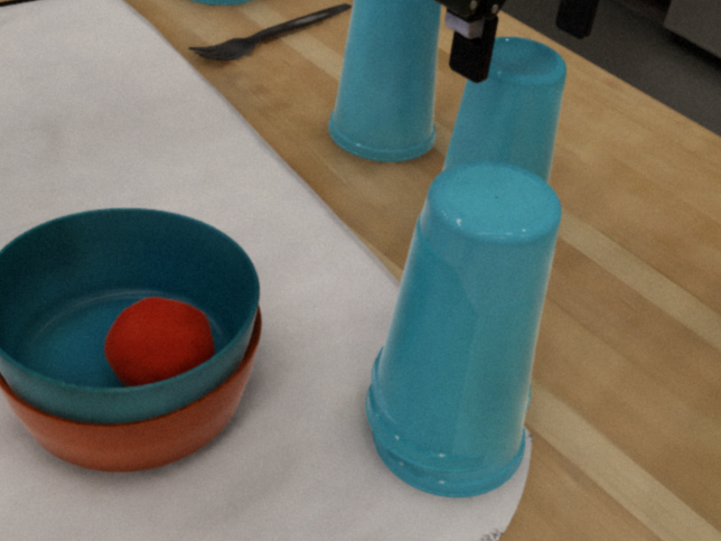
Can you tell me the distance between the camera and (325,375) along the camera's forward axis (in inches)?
19.68

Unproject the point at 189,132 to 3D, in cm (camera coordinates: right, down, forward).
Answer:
(-11.4, -9.2, 65.6)

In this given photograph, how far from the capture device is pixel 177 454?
0.44 metres

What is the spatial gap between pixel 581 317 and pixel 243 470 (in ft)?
0.71

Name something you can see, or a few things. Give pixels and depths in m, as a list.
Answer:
- orange bowl (127, 451): 0.424 m

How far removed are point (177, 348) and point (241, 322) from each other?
0.05m

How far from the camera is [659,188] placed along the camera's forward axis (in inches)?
26.01

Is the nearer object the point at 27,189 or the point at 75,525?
the point at 75,525

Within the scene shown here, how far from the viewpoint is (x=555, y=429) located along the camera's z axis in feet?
1.60

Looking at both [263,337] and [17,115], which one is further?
[17,115]

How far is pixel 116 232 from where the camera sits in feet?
1.60

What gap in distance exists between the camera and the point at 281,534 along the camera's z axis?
0.43 m

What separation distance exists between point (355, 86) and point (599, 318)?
0.22 meters

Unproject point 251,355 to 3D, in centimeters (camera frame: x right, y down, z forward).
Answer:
(-4.9, 3.8, 44.1)

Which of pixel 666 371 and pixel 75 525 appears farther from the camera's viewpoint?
pixel 666 371

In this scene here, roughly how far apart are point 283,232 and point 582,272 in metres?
0.18

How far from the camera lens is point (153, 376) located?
0.42 meters

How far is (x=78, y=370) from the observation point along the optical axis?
461mm
